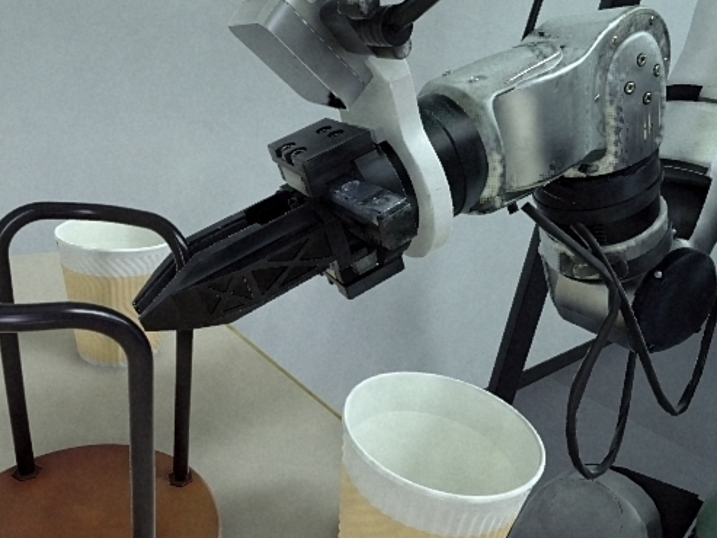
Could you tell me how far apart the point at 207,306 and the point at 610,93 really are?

They're about 0.191 metres apart.

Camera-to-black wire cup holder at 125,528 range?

I'd estimate 0.194 metres.

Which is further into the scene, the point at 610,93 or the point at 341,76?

It's the point at 610,93.

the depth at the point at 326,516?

Estimated at 0.248 metres.

